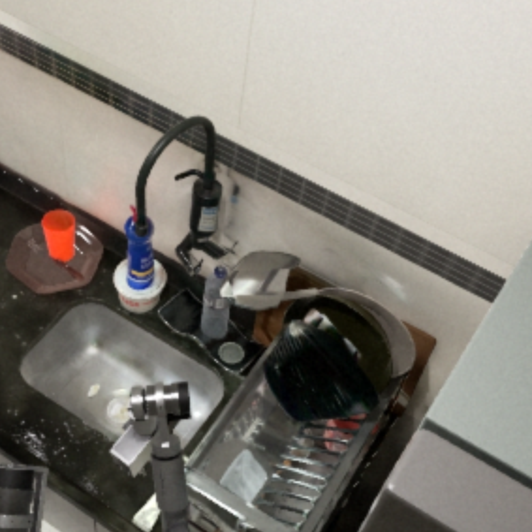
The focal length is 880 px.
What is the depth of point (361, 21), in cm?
132.3
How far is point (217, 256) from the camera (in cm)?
183.0
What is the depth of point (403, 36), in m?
1.30
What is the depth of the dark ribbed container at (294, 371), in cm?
159.8
